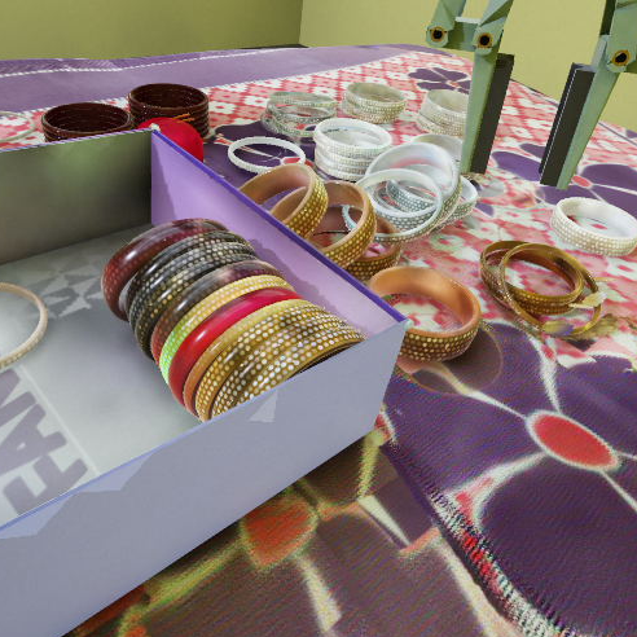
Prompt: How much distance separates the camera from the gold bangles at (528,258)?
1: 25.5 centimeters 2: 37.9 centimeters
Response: 2

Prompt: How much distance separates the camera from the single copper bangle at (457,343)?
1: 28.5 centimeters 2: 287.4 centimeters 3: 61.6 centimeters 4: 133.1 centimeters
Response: 1

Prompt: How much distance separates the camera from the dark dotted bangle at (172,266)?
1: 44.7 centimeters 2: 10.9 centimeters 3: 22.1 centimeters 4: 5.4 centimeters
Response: 3

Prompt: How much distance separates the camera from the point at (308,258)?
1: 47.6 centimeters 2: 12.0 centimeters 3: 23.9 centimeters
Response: 3

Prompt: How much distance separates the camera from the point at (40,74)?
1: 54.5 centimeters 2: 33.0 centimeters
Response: 1

